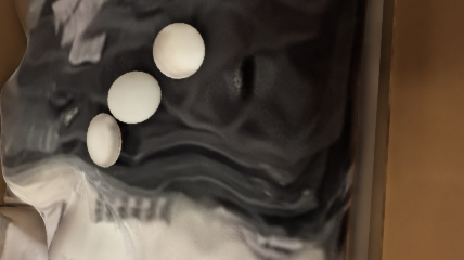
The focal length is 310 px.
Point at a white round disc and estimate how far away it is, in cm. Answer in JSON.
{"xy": [137, 104], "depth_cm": 25.1}
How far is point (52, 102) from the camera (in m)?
0.318
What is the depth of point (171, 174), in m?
0.265
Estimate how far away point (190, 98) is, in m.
0.250
